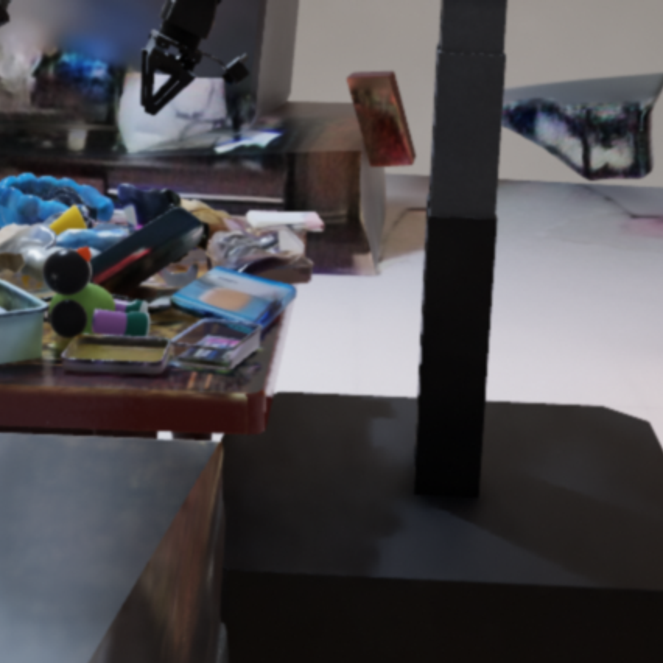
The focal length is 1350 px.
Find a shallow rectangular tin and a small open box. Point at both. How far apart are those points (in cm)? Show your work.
Shallow rectangular tin: pixel (87, 357), depth ≈ 133.1 cm
Small open box: pixel (217, 347), depth ≈ 131.4 cm
Difference in the image plane ≈ 12.9 cm
Depth difference = 133.1 − 131.4 = 1.7 cm
Straight-line distance = √(difference in the image plane² + depth difference²) = √(12.9² + 1.7²) = 13.0 cm
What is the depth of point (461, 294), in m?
1.593
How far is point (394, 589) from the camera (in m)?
1.459
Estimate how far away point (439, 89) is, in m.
1.523
